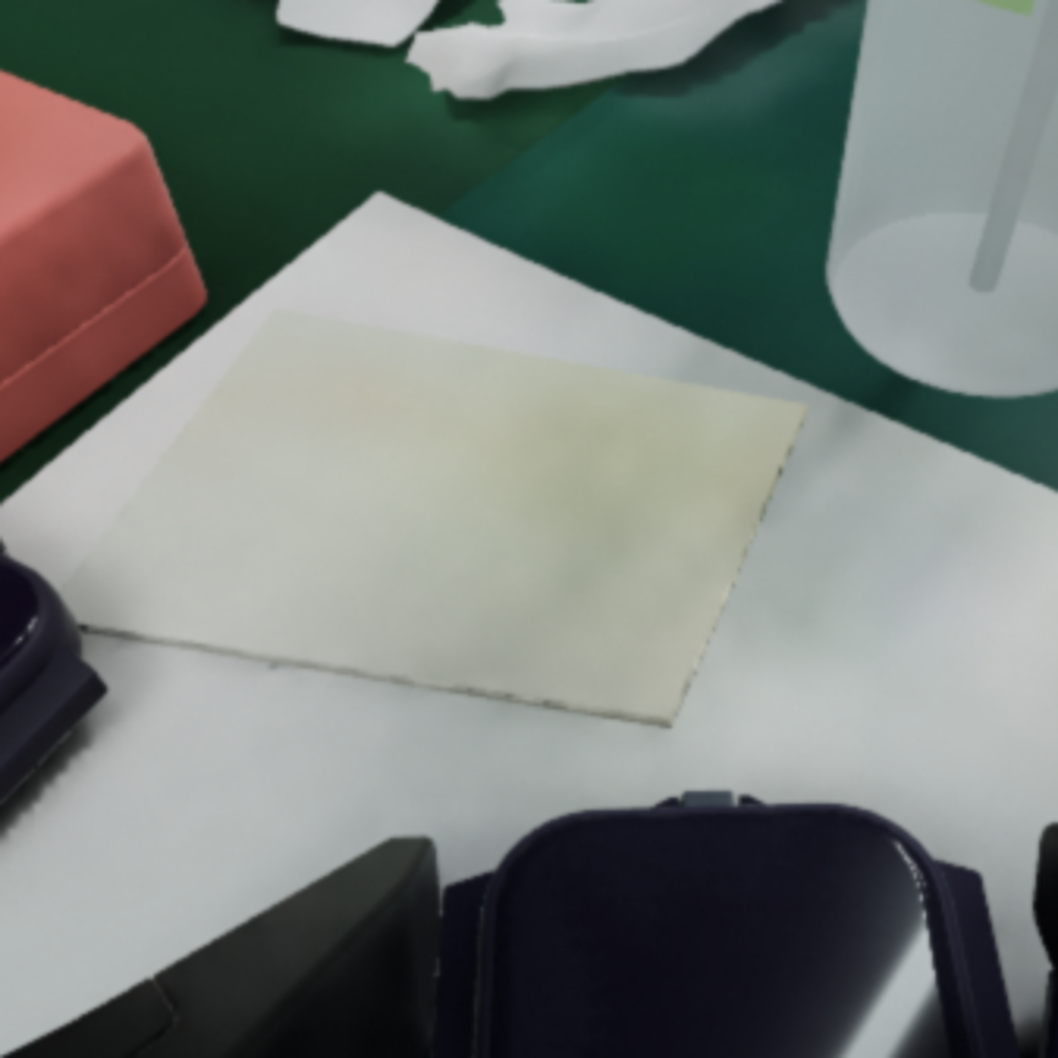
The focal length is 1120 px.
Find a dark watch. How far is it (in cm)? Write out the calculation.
Pixel: (739, 1037)
Opposite edges: (433, 1020), (1007, 1004)
Apparent size = √((1007 - 433)² + (1020 - 1004)²) = 574 px
Physical size ≈ 6.1 cm
Distance = focal length × physical size / apparent size = 1120 × 6.1 / 574 = 11.9 cm
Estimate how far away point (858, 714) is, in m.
0.150
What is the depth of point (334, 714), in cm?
15.2
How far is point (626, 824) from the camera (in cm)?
12.5
